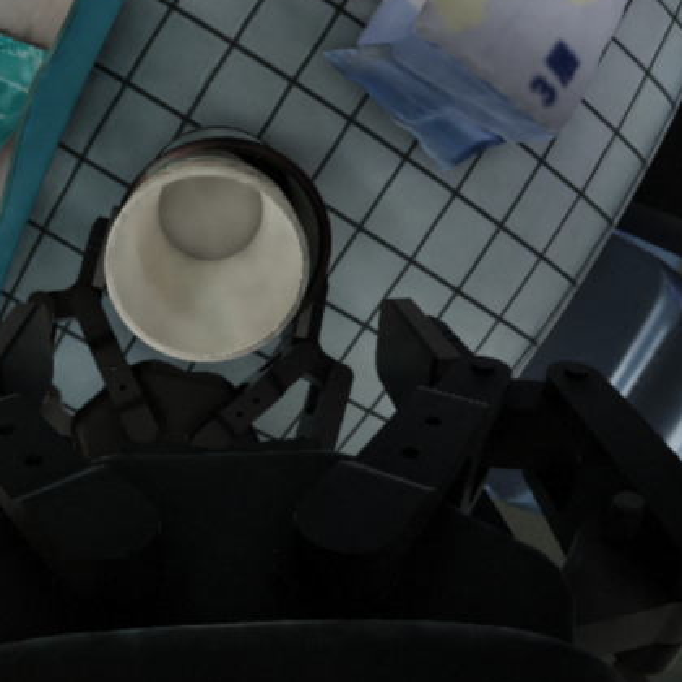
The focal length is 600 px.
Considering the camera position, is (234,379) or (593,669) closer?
(593,669)

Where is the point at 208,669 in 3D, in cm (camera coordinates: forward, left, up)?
(2.7, 0.6, -1.7)

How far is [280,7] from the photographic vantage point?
27.5 cm

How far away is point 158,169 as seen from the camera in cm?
20.7

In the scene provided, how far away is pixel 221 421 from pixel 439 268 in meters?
0.175

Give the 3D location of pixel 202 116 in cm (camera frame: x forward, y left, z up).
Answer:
(29.0, 7.1, 11.6)

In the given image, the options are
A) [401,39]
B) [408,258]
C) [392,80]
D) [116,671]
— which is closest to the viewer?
[116,671]

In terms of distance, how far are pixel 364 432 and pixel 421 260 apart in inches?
4.71

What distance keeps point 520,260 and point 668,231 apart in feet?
0.926

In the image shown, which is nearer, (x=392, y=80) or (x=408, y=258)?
(x=392, y=80)

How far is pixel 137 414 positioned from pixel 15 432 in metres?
0.157

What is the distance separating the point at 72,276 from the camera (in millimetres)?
311

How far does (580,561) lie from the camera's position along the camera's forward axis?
3.08 inches

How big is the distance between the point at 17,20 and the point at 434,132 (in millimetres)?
231

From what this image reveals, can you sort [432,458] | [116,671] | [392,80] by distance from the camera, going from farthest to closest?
[392,80], [432,458], [116,671]

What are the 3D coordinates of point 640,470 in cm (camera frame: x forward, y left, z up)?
(8.5, -4.6, -2.1)

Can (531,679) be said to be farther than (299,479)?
No

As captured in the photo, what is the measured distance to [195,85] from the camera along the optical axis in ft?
0.928

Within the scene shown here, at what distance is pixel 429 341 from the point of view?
0.419ft

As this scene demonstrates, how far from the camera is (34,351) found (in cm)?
12.6

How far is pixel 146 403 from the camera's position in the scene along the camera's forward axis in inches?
9.33

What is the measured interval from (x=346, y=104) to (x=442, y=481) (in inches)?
10.62

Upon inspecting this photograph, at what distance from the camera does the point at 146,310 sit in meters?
0.221
